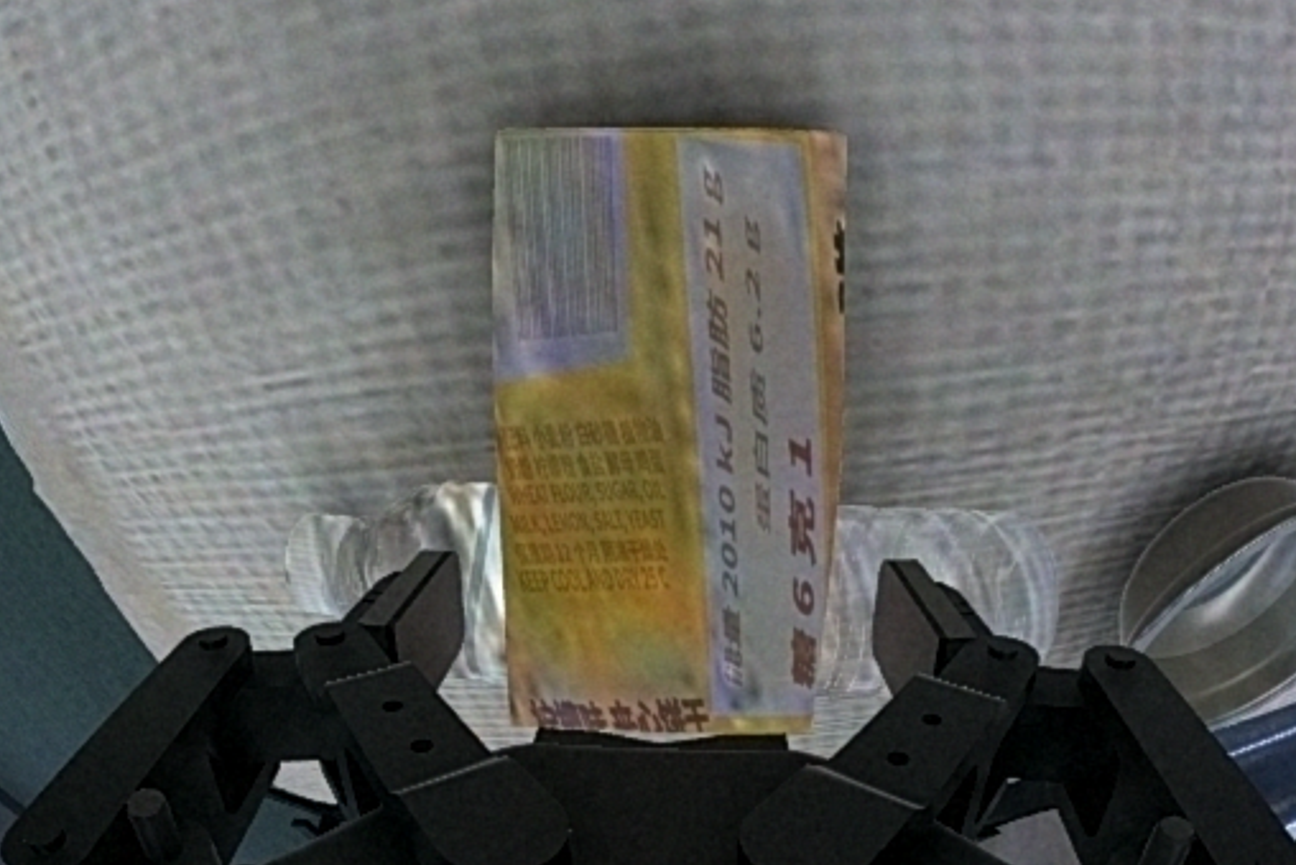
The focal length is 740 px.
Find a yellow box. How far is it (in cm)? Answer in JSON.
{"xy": [684, 475], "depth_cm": 14.9}
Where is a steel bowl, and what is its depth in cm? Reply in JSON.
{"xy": [1261, 572], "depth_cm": 23.5}
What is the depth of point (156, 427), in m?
0.215
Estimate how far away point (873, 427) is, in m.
0.205
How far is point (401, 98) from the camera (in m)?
0.155
